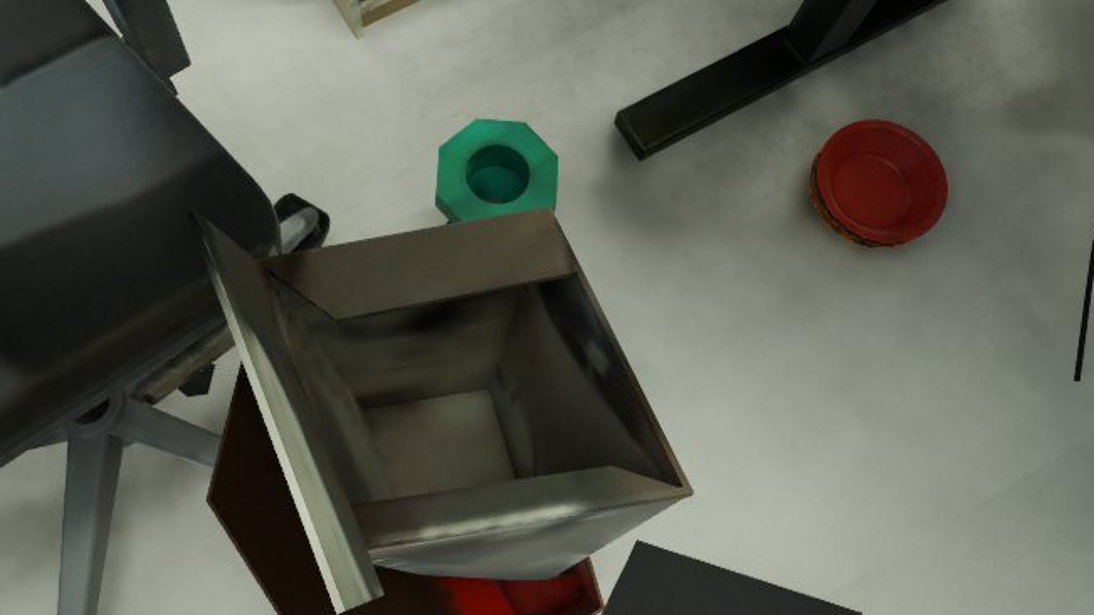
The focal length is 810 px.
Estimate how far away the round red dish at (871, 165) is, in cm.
104.4
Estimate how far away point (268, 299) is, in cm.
45.1
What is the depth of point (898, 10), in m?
1.13
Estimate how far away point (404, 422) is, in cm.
82.8
